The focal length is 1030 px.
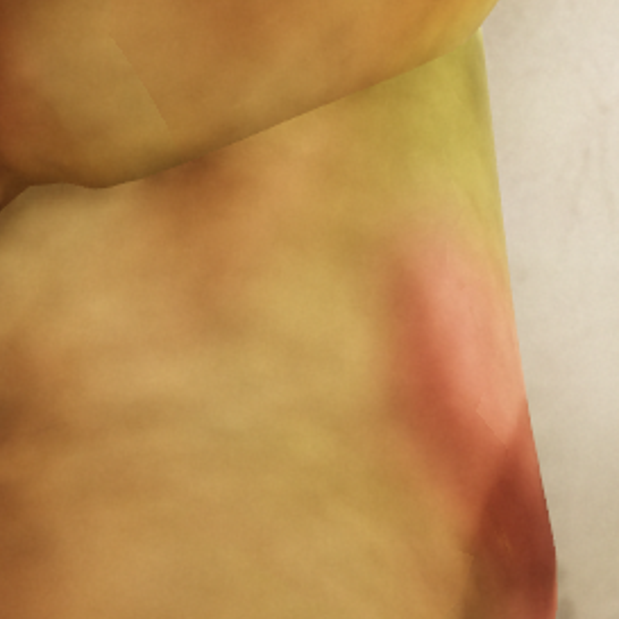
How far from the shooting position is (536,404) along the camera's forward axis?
13.3 cm

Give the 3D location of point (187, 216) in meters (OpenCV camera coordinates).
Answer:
(-0.009, -0.007, 0.078)

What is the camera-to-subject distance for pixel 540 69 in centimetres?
14.5

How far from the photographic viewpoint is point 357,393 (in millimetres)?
79

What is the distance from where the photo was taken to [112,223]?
78 mm

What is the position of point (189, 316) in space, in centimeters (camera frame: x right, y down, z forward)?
(-0.9, 0.0, 7.5)

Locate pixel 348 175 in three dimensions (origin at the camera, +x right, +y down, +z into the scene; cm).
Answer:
(0.3, -1.1, 8.4)

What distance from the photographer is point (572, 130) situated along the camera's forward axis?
143mm

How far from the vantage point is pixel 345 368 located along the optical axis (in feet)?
0.259

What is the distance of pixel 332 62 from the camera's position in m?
0.082

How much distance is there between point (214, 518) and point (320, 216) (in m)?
0.030

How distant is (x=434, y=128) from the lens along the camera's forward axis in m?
0.093

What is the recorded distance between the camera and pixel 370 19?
0.081m
